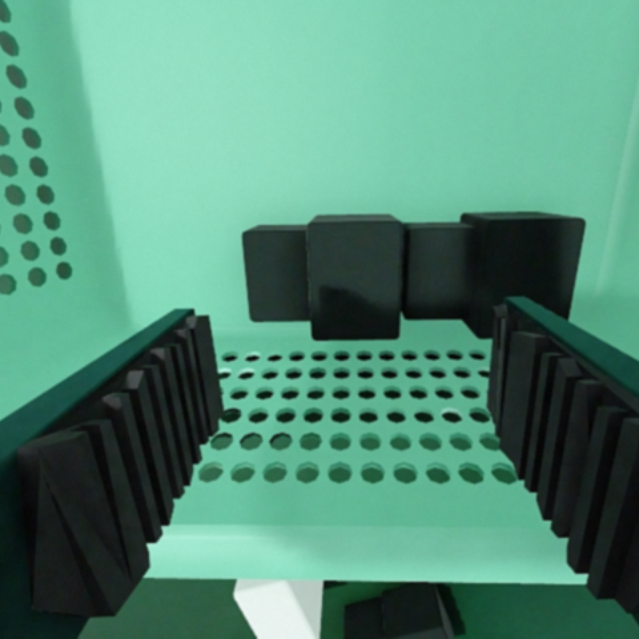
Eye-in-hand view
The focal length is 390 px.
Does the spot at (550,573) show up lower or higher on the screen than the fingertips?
Lower

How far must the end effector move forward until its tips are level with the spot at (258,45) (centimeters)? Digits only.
11

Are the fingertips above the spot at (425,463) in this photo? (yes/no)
Yes

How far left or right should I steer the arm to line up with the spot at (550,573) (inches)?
2 right

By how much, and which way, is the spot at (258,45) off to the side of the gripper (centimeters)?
4 left

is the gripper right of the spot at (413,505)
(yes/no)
No

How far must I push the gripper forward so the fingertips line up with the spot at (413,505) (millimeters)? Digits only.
15

